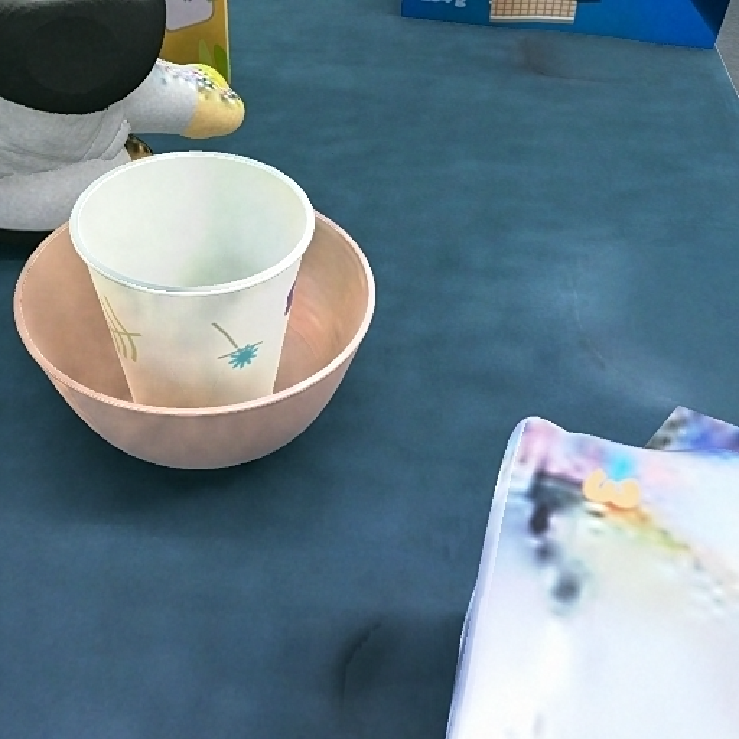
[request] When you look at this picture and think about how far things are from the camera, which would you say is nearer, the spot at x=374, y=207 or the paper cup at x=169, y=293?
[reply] the paper cup at x=169, y=293
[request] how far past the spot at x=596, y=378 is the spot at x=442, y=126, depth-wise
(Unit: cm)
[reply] around 13.7 cm
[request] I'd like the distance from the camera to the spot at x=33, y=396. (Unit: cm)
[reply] around 33.6 cm
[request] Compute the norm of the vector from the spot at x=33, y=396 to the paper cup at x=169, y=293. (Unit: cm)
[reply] around 11.3 cm
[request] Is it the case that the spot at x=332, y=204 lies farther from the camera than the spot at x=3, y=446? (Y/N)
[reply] Y
